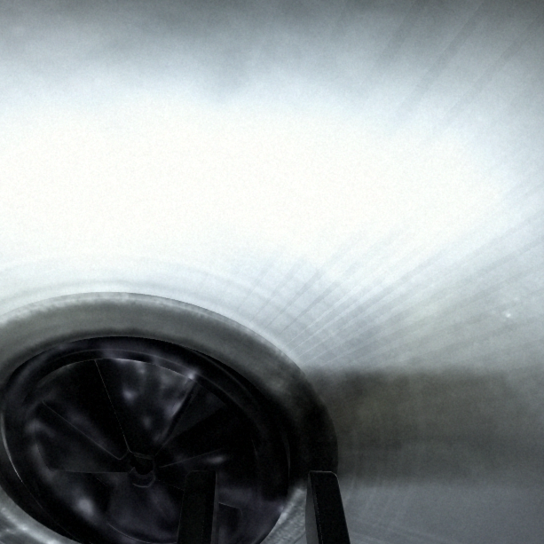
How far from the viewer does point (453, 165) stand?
83mm

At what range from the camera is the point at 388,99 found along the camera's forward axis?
3.04 inches

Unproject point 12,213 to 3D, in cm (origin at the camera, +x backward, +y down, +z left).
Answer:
(-8.3, -1.2, 5.3)

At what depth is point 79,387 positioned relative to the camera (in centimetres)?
12.4

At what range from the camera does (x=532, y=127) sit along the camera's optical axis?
81 millimetres

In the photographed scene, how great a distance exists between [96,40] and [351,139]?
0.048 metres

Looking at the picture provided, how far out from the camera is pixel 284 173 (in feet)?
0.270

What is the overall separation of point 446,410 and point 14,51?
122mm

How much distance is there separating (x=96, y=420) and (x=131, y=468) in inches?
0.70

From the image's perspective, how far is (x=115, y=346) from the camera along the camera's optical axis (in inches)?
4.04

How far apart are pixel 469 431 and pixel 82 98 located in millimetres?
120

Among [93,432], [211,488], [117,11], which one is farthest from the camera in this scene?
[93,432]

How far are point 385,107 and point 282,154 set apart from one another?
20 mm

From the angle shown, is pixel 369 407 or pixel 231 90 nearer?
pixel 231 90

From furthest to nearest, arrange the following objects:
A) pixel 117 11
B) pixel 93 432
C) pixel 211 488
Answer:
1. pixel 93 432
2. pixel 211 488
3. pixel 117 11

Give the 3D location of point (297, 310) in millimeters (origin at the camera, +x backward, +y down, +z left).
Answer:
(-96, 9, -6)

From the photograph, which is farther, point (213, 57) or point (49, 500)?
point (49, 500)

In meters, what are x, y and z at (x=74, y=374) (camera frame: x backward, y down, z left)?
(-0.125, 0.031, 0.061)

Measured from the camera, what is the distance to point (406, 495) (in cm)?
12.3

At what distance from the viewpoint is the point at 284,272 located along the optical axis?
3.60 inches

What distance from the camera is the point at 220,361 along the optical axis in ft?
0.343

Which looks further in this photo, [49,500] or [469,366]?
[49,500]

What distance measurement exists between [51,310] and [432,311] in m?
0.087
